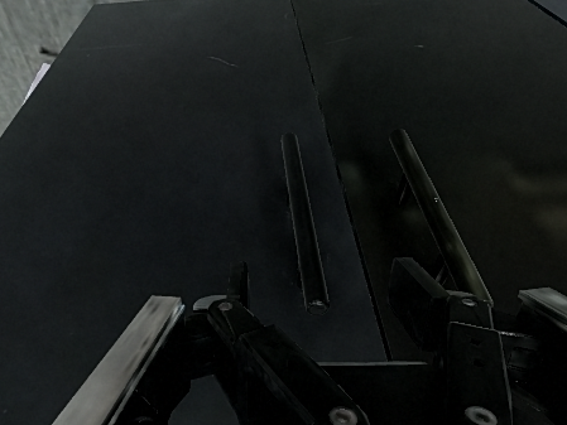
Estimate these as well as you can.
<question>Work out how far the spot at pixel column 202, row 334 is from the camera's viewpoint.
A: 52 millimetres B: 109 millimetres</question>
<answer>B</answer>
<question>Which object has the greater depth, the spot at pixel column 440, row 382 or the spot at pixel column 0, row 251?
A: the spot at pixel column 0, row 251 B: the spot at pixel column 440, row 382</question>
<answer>A</answer>
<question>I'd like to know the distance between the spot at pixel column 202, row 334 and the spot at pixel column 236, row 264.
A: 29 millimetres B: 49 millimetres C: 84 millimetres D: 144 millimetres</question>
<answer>B</answer>
